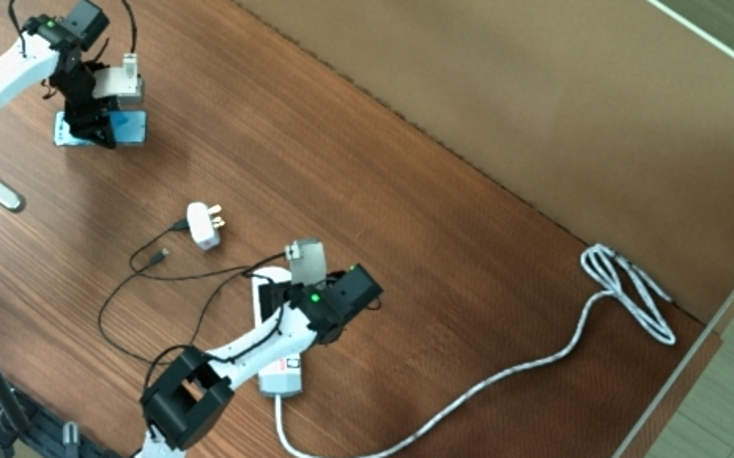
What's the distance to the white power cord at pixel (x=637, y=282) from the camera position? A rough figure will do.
3.7 metres
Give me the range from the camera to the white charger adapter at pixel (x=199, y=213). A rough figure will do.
3.7 metres
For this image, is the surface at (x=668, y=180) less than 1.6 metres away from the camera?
nope
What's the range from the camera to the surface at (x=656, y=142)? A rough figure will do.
3.3 metres
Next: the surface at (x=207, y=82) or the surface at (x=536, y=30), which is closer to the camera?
the surface at (x=536, y=30)
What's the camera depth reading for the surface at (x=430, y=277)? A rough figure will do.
3.7 metres
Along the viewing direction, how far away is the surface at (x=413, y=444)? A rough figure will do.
3.6 metres
